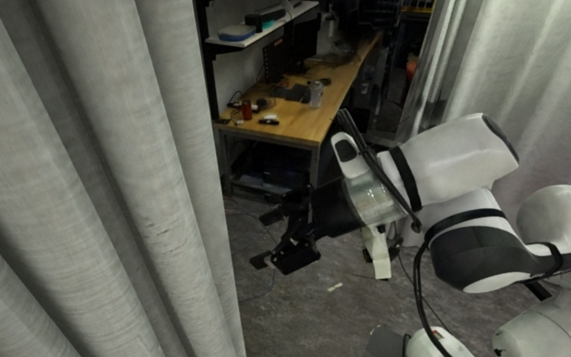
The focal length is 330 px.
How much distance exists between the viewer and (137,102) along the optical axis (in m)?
0.247

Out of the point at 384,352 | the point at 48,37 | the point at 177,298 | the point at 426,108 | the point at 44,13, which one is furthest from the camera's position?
the point at 426,108

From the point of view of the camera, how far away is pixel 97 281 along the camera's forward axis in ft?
0.837

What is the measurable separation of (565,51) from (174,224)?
6.981 ft

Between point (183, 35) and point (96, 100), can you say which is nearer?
point (96, 100)

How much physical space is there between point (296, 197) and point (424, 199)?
0.201 meters

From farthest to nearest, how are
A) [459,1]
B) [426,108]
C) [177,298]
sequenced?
1. [426,108]
2. [459,1]
3. [177,298]

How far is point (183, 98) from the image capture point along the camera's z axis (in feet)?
1.130

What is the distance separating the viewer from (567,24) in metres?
1.625

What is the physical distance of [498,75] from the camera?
1.821 metres

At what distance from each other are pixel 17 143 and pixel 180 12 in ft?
0.632

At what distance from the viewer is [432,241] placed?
0.416 m

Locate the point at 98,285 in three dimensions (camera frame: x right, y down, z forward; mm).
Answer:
(-154, 89, 258)

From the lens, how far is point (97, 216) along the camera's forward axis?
0.800ft

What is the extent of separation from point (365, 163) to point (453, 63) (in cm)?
188.7

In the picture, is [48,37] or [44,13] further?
[48,37]

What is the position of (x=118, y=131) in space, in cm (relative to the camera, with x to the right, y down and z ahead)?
(-13.0, -3.6, 25.1)

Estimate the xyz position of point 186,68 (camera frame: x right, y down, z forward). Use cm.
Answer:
(-10.2, -11.0, 33.4)

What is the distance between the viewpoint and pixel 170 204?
0.297 meters

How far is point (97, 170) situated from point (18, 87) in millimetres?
124

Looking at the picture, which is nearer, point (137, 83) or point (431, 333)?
point (137, 83)

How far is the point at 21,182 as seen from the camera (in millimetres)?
193

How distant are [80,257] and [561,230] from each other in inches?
23.03
